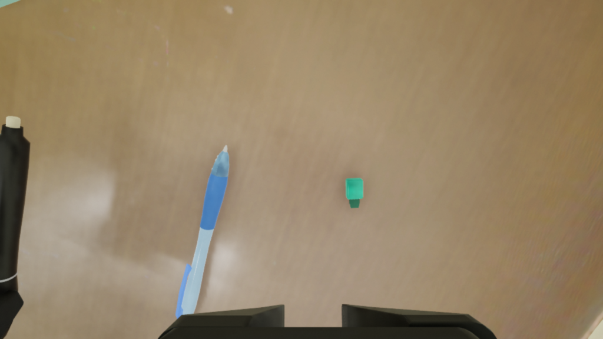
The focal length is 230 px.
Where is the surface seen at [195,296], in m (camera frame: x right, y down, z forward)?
(-0.074, 0.088, 0.161)

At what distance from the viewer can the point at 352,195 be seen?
0.484 feet

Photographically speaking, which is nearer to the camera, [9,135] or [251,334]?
[251,334]

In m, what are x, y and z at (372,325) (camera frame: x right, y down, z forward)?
(0.023, 0.050, 0.074)

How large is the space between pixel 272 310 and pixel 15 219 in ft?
0.447

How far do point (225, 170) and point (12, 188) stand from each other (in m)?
0.095

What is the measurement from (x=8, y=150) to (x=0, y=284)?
0.243ft

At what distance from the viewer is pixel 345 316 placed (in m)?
0.110

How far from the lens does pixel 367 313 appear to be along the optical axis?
7.9 centimetres

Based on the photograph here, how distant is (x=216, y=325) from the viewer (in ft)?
0.167

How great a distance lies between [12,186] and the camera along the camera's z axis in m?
0.107

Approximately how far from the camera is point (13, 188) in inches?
4.25

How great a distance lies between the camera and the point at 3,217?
0.109m

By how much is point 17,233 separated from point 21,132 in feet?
0.175

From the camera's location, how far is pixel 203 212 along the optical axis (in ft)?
0.480

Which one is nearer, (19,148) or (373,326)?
(373,326)
